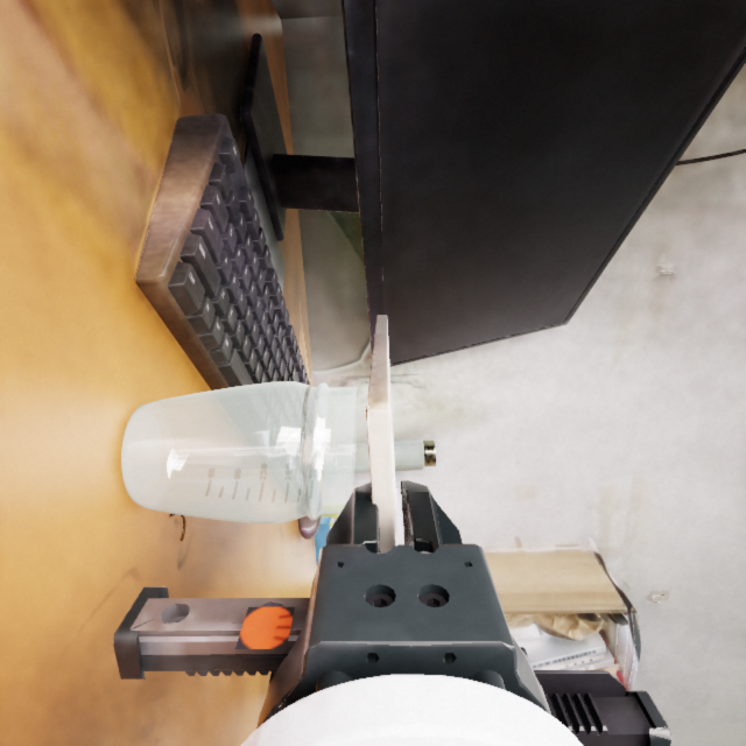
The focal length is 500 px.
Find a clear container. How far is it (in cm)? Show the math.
Pixel: (217, 433)
Edge pixels: (121, 452), (355, 452)
Size in pixels = 355 - 121 = 234 px
True size ≈ 10.6 cm
Distance = focal length * true size / size in pixels = 500 * 10.6 / 234 = 22.6 cm
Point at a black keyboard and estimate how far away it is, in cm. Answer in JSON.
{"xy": [203, 237], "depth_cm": 27.7}
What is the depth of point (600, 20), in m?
0.328
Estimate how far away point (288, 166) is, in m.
0.538
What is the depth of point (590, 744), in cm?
11.0
